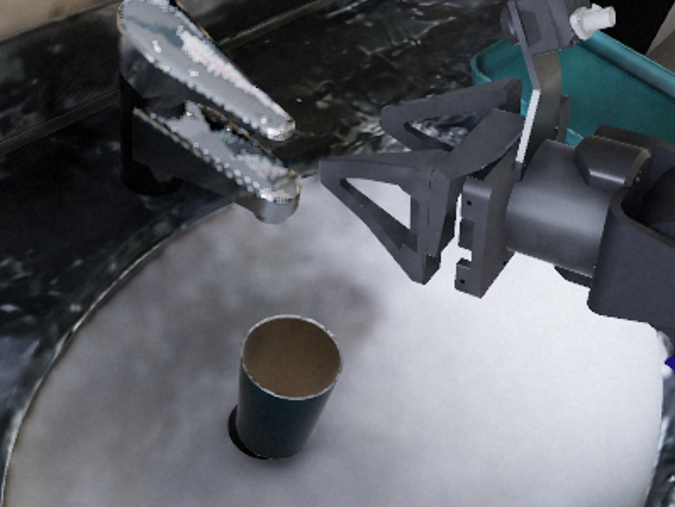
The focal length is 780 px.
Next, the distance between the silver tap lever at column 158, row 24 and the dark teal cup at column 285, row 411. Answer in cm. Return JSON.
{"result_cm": 26.8}
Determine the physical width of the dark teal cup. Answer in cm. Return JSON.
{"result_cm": 6.8}
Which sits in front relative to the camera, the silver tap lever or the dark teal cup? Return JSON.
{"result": "silver tap lever"}
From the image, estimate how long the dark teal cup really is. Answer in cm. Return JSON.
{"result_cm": 11.4}
